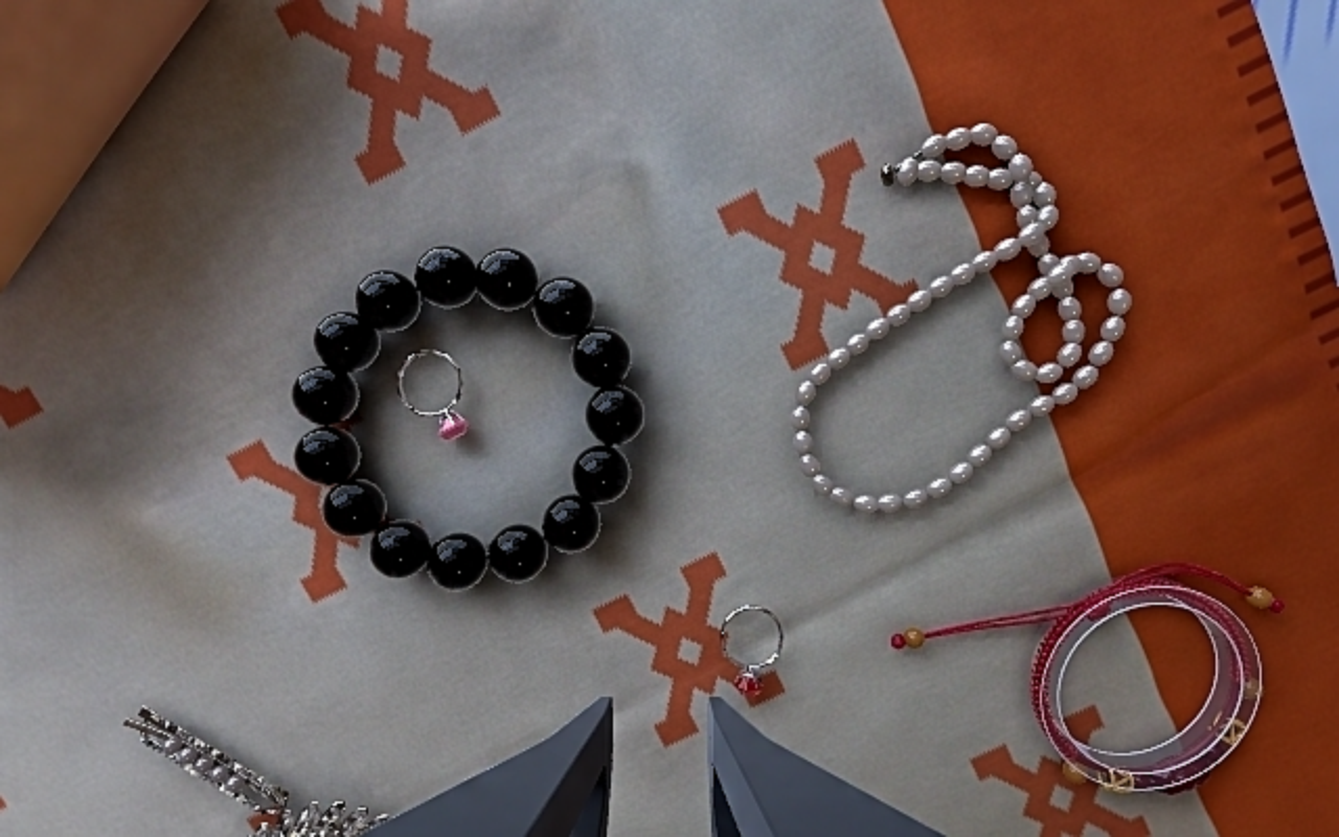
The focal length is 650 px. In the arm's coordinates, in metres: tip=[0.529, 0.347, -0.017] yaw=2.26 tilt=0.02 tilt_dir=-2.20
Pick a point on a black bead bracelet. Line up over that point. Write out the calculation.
Black bead bracelet: at (507, 281)
Spot straight below the gripper: (663, 626)
Gap right in the image ≈ -0.038 m
Gap up in the image ≈ 0.097 m
Image right, in the arm's axes = (cos(yaw), sin(yaw)) = (cos(2.26), sin(2.26)) = (-0.636, 0.772)
Image up, in the arm's axes = (-sin(yaw), cos(yaw)) = (-0.772, -0.636)
Move = gap right × image right + gap up × image up = -0.038 × (-0.636, 0.772) + 0.097 × (-0.772, -0.636) = (-0.051, -0.091) m
Goal = tip + move = (0.529, 0.347) + (-0.051, -0.091) = (0.478, 0.256) m
Length of the move = √((-0.051)² + (-0.091)²) = 0.104 m
Lined up before moving (within 0.02 m)? 0.104 ≥ 0.02, so no
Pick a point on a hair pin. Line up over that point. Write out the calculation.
Hair pin: at (218, 777)
Spot straight below the gripper: (663, 626)
Gap right in the image ≈ -0.128 m
Gap up in the image ≈ -0.042 m
Image right, in the arm's axes = (cos(yaw), sin(yaw)) = (cos(2.26), sin(2.26)) = (-0.636, 0.772)
Image up, in the arm's axes = (-sin(yaw), cos(yaw)) = (-0.772, -0.636)
Move = gap right × image right + gap up × image up = -0.128 × (-0.636, 0.772) + (-0.042) × (-0.772, -0.636) = (0.114, -0.072) m
Goal = tip + move = (0.529, 0.347) + (0.114, -0.072) = (0.643, 0.275) m
Length of the move = √(0.114² + (-0.072)²) = 0.135 m
Lined up before moving (within 0.02 m)? 0.135 ≥ 0.02, so no
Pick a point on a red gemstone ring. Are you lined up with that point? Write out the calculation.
Red gemstone ring: at (747, 679)
Spot straight below the gripper: (663, 626)
Gap right in the image ≈ 0.024 m
Gap up in the image ≈ -0.012 m
Image right, in the arm's axes = (cos(yaw), sin(yaw)) = (cos(2.26), sin(2.26)) = (-0.636, 0.772)
Image up, in the arm's axes = (-sin(yaw), cos(yaw)) = (-0.772, -0.636)
Move = gap right × image right + gap up × image up = 0.024 × (-0.636, 0.772) + (-0.012) × (-0.772, -0.636) = (-0.006, 0.026) m
Goal = tip + move = (0.529, 0.347) + (-0.006, 0.026) = (0.523, 0.373) m
Length of the move = √((-0.006)² + 0.026²) = 0.027 m
Lined up (within 0.02 m)? 0.027 ≥ 0.02, so no
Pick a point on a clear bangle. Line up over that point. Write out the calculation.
Clear bangle: at (1243, 695)
Spot straight below the gripper: (663, 626)
Gap right in the image ≈ 0.161 m
Gap up in the image ≈ -0.014 m
Image right, in the arm's axes = (cos(yaw), sin(yaw)) = (cos(2.26), sin(2.26)) = (-0.636, 0.772)
Image up, in the arm's axes = (-sin(yaw), cos(yaw)) = (-0.772, -0.636)
Move = gap right × image right + gap up × image up = 0.161 × (-0.636, 0.772) + (-0.014) × (-0.772, -0.636) = (-0.092, 0.133) m
Goal = tip + move = (0.529, 0.347) + (-0.092, 0.133) = (0.437, 0.480) m
Length of the move = √((-0.092)² + 0.133²) = 0.162 m
Lined up before moving (within 0.02 m)? 0.162 ≥ 0.02, so no
